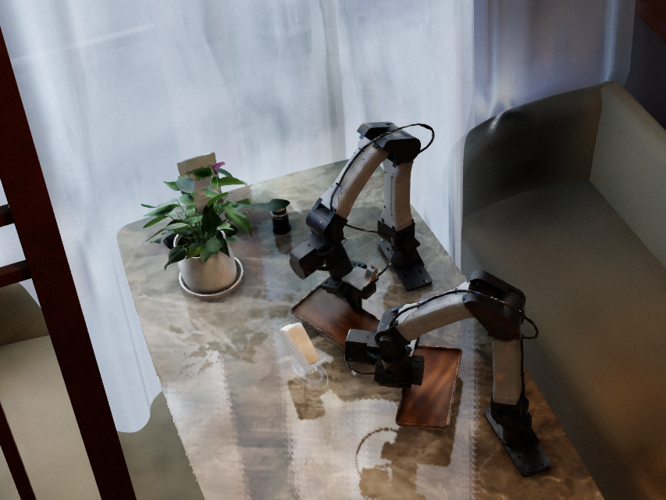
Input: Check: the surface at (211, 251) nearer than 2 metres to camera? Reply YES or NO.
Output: NO
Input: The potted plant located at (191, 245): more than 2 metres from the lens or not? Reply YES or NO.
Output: YES
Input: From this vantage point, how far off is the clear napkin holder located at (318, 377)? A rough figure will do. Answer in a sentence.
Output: The scene depth at the clear napkin holder located at (318, 377) is 3.0 metres.
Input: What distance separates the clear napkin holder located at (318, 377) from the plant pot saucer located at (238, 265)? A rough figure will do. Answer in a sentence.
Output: Measured in 3D, the distance from the clear napkin holder located at (318, 377) to the plant pot saucer located at (238, 265) is 0.4 metres.
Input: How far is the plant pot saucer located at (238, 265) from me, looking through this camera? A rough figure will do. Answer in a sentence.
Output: The scene depth at the plant pot saucer located at (238, 265) is 3.3 metres.
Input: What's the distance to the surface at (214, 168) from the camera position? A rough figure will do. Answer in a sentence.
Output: Along the camera's viewing axis, the surface at (214, 168) is 3.2 metres out.
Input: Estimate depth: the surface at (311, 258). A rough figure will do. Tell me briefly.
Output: The surface at (311, 258) is at a depth of 3.0 metres.
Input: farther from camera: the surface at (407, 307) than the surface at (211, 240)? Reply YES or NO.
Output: NO
